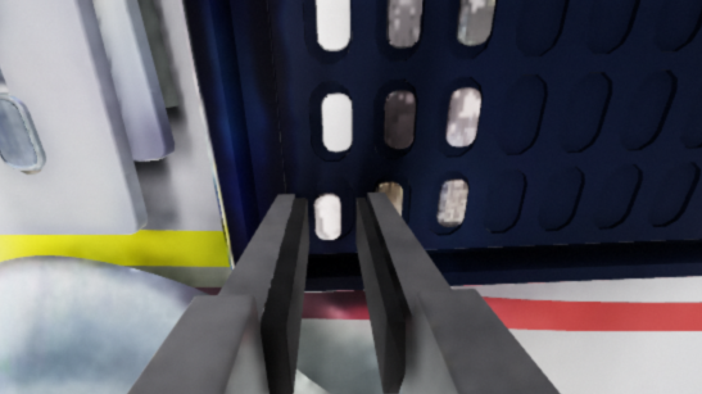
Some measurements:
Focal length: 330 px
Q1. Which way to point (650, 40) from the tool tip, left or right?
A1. right

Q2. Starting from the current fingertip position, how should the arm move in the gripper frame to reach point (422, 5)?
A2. 2.0 cm right, 4.6 cm up, 0.9 cm forward

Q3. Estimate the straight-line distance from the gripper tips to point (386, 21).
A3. 4.5 cm

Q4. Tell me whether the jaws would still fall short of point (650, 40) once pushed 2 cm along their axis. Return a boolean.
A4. false

